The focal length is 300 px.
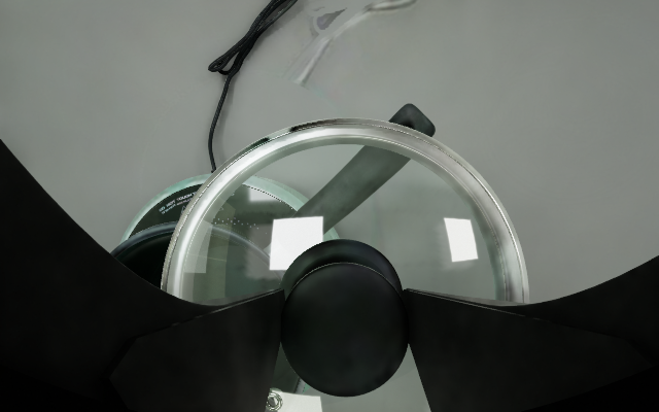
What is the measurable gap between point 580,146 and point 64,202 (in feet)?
2.183

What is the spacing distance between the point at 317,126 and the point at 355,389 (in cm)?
12.2

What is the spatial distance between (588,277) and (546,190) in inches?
4.55

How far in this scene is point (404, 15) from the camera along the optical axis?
1.199ft

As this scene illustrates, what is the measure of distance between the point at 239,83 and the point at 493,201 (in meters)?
0.343

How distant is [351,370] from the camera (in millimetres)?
107

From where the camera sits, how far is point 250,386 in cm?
7.5

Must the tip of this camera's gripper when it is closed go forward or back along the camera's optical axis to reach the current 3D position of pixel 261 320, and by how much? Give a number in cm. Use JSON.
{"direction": "back", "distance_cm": 3.8}

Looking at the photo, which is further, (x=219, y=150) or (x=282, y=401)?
(x=219, y=150)

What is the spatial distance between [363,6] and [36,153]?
18.91 inches

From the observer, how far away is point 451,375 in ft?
0.248

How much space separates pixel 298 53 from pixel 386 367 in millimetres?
374

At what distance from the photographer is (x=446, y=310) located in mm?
77

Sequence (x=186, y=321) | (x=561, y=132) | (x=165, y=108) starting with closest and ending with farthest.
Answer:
(x=186, y=321) < (x=561, y=132) < (x=165, y=108)

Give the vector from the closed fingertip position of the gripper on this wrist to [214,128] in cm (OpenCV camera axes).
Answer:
(-14.8, -13.5, 25.2)

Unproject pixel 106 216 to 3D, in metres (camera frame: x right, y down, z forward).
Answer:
(-0.302, 0.015, 0.403)

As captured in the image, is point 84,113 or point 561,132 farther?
point 84,113

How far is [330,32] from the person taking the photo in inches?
14.69

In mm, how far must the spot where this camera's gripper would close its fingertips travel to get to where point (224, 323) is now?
70

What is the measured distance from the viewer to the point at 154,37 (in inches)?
15.41

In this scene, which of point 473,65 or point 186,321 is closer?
point 186,321

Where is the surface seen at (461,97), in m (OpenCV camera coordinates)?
(0.161, -0.132, 0.362)

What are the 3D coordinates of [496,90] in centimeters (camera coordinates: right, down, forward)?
(20.2, -14.0, 35.9)

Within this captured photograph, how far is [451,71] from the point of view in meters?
0.362

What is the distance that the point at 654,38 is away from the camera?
344 millimetres

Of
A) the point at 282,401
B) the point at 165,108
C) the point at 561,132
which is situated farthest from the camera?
the point at 165,108

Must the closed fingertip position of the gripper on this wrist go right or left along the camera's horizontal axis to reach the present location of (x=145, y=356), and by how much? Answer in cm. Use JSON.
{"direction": "left", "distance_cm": 2.6}
